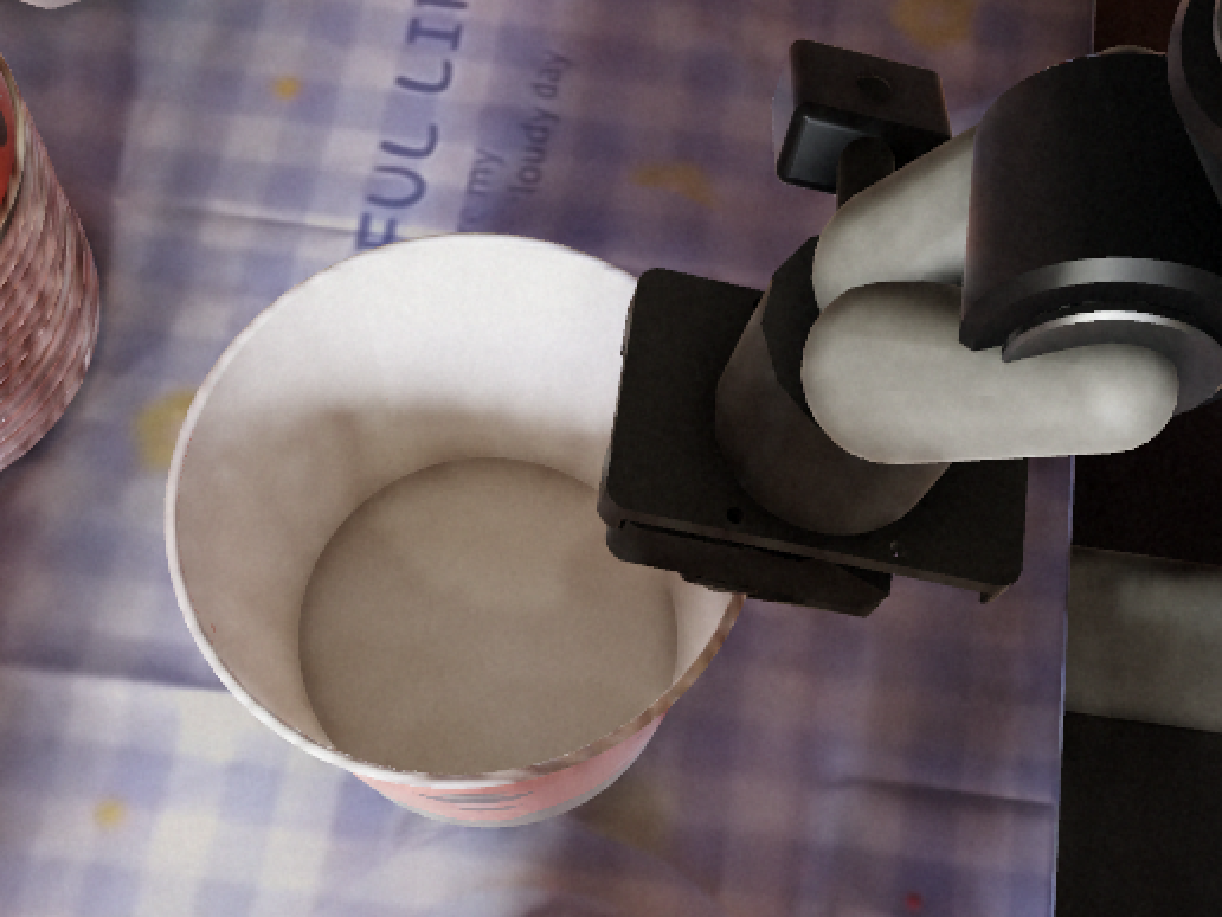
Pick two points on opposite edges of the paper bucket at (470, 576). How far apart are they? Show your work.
Real size ≈ 17.9 cm
Edges: (344, 258), (538, 821)
Size in pixels = √((538 - 344)² + (821 - 258)²) = 595 px
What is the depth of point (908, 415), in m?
0.362
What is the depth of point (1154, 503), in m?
1.515
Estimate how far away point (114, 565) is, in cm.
68.7
